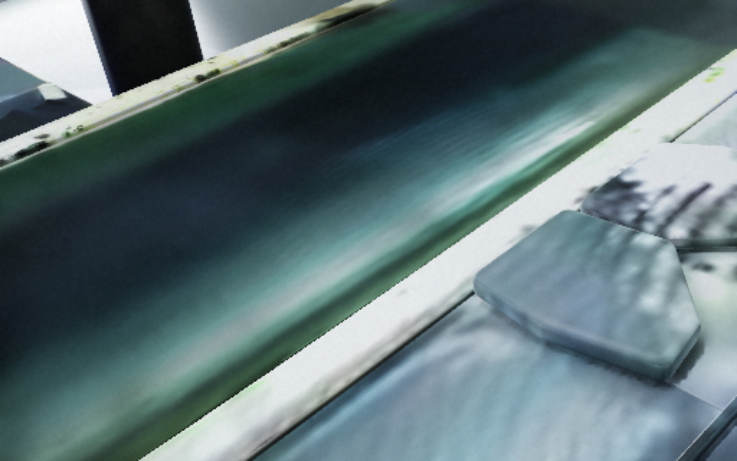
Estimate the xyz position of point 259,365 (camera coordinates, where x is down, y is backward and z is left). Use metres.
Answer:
(0.080, -0.457, 0.065)

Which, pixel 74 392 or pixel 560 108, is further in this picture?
pixel 560 108

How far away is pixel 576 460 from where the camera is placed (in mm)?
368

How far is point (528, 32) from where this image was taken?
85.8 centimetres

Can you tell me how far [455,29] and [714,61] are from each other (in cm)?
29.0

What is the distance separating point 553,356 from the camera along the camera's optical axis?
1.404 ft

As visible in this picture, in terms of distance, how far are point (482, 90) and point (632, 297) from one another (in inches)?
14.04

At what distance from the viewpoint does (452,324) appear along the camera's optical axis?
0.461m

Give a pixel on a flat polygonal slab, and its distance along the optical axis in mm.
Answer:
(567, 260), 472 mm

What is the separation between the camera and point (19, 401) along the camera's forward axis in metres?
0.457

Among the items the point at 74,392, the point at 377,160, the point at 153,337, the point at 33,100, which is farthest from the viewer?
the point at 33,100

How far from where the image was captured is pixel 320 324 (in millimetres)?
481

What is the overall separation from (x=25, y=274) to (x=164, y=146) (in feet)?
0.666

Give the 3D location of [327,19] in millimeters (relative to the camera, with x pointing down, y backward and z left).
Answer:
(-265, -966, 52)

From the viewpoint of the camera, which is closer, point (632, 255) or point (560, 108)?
point (632, 255)

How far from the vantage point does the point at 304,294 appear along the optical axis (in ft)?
1.670

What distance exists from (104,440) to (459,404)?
0.196 m

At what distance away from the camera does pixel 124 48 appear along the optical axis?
0.949 metres
